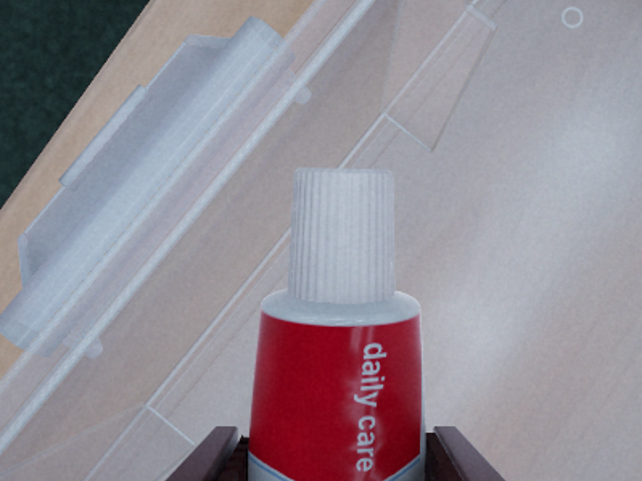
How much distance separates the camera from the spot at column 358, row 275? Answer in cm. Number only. 8
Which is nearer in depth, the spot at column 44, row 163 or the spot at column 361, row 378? spot at column 361, row 378
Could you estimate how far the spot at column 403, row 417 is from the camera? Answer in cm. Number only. 9
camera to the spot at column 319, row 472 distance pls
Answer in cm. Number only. 9
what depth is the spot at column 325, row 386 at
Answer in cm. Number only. 8
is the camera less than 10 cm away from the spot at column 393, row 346 Yes.
